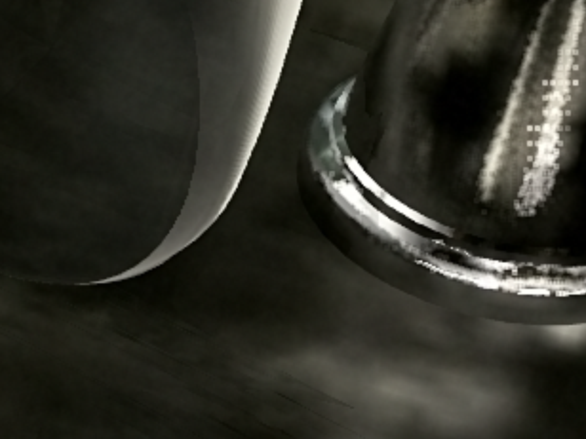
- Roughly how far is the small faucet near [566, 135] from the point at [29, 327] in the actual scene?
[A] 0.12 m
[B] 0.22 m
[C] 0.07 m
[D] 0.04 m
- C
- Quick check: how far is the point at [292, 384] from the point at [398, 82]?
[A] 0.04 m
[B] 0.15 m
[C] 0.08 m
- A
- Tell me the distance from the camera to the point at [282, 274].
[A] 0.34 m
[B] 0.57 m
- B
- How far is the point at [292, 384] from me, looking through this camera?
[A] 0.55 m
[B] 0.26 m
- A
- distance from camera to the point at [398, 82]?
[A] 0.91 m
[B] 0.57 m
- B
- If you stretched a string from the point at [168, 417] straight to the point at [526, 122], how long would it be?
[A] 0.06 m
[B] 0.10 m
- A
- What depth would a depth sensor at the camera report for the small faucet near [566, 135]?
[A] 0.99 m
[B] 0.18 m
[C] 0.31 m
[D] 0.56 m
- D
